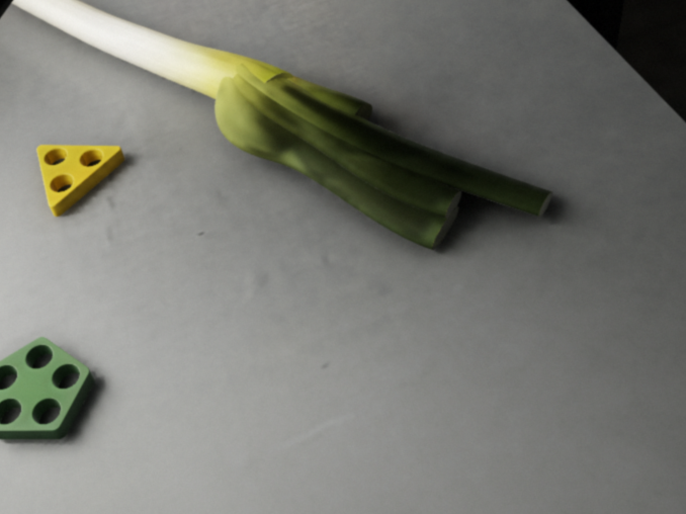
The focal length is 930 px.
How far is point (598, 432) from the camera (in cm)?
35.8
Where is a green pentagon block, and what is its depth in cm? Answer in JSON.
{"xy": [26, 387], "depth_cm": 41.6}
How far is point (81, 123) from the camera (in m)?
0.53
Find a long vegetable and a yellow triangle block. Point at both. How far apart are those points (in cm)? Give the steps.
Long vegetable: at (397, 176), depth: about 43.3 cm
Yellow triangle block: at (63, 201), depth: about 48.5 cm
Gap in the image plane: about 16.5 cm
Depth gap = 48.5 - 43.3 = 5.2 cm
Distance = sqrt(gap in the image plane^2 + depth gap^2) = sqrt(16.5^2 + 5.2^2) = 17.3 cm
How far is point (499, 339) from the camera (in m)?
0.39
